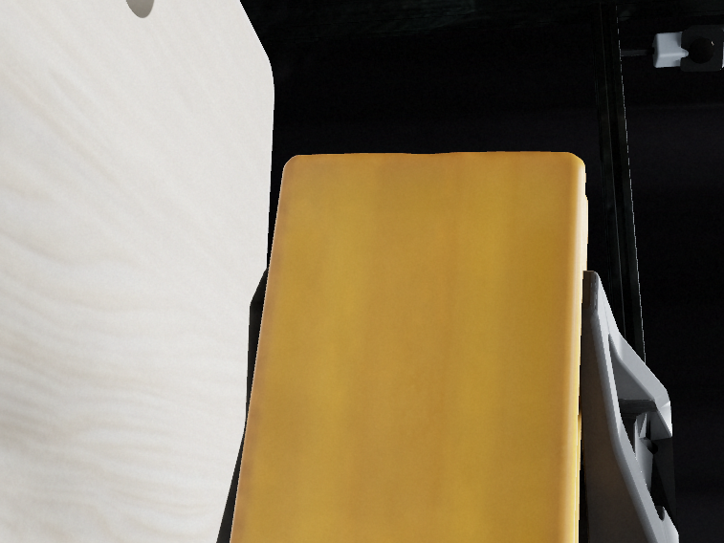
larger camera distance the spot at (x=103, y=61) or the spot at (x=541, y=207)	the spot at (x=103, y=61)
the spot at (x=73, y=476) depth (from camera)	35.3 cm
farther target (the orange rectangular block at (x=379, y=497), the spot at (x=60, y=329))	the spot at (x=60, y=329)
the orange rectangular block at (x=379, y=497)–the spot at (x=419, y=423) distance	1.7 cm
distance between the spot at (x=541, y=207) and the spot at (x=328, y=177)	4.9 cm
